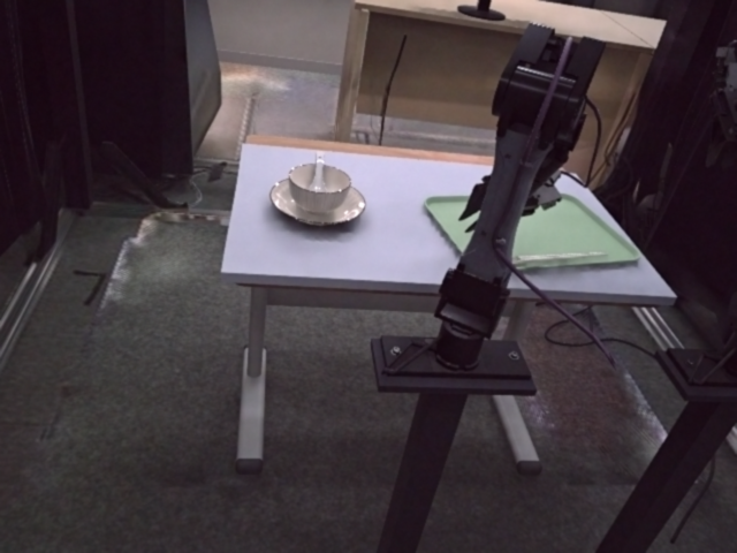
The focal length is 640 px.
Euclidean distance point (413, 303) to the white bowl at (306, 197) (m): 0.626
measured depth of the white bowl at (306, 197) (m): 1.139
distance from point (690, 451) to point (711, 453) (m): 0.042
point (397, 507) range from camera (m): 1.074
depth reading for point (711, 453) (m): 1.061
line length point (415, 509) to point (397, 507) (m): 0.030
